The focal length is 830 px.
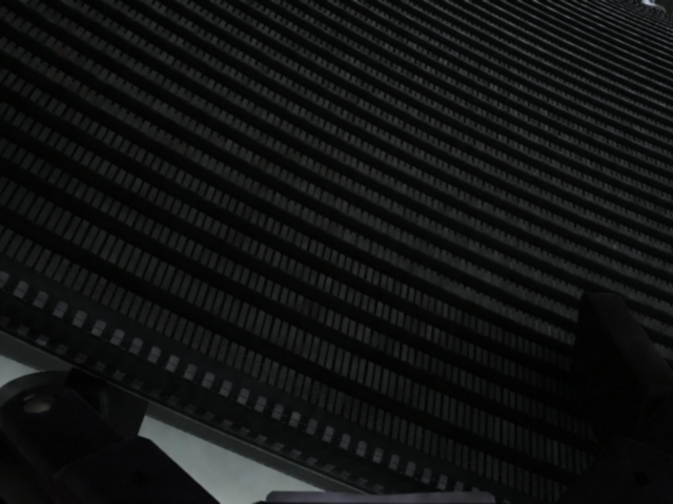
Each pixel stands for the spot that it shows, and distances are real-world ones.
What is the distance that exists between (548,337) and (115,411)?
0.298 ft

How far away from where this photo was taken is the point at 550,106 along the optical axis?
0.238m

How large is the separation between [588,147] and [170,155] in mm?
129

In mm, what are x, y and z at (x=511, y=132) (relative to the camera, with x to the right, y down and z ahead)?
(46, -32, 221)

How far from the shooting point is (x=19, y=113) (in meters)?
0.144

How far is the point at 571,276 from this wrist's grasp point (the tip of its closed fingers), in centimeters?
5.0

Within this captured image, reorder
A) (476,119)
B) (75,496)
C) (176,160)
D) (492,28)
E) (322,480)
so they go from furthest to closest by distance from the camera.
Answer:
(322,480) → (492,28) → (476,119) → (176,160) → (75,496)

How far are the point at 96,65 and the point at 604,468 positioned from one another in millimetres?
117

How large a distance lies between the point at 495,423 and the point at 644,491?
6.0cm

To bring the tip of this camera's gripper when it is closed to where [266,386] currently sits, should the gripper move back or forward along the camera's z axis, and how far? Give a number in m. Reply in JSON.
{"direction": "back", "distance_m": 0.043}

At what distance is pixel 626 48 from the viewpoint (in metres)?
0.291

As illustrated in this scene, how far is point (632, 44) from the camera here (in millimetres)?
297

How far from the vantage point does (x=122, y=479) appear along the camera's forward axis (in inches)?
3.97

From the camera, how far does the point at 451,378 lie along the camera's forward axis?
161 millimetres

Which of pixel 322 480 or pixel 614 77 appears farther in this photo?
pixel 322 480

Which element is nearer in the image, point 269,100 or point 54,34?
point 54,34

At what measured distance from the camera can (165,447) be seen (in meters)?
1.073

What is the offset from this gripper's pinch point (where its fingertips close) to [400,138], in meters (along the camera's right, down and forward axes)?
(0.010, -0.039, 0.017)

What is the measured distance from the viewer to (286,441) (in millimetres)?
139

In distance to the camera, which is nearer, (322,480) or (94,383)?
(94,383)

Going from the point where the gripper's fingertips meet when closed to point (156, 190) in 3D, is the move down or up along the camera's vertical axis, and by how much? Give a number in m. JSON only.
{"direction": "up", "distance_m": 0.023}

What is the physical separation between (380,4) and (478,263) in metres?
0.088

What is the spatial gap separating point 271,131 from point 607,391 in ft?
0.278

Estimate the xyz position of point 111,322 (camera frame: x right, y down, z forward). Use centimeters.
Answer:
(-3.5, 1.1, 13.1)

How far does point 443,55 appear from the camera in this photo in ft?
0.760

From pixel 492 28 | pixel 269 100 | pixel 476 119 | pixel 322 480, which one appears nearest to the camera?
pixel 269 100

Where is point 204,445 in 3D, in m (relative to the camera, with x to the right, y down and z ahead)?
(-0.177, 0.260, 1.115)
